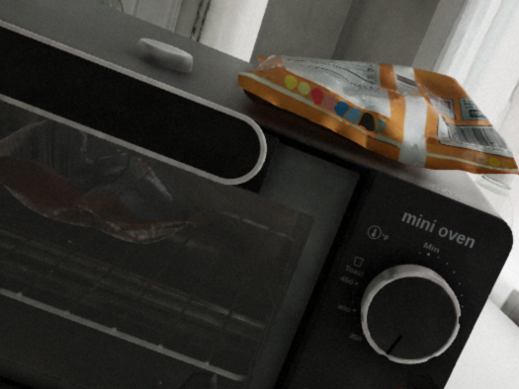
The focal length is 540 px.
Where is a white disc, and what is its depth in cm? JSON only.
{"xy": [147, 50], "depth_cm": 26.2}
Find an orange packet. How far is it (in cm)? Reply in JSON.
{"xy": [391, 101], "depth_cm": 26.3}
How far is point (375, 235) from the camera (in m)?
0.24
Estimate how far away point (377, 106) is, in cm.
25.4
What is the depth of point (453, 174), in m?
0.30
